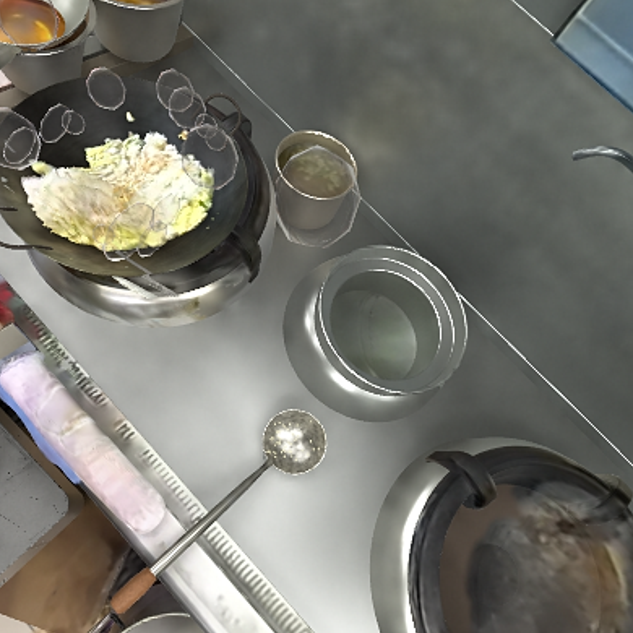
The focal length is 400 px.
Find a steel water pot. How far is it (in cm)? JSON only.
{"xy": [343, 344], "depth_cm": 91.2}
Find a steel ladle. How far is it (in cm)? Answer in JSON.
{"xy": [291, 435], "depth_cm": 81.9}
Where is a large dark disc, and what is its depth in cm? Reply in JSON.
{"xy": [523, 591], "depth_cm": 84.3}
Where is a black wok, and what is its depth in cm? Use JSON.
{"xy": [34, 237], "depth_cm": 67.5}
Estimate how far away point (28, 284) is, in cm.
82.0
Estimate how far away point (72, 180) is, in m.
0.729
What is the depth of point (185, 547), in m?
0.655
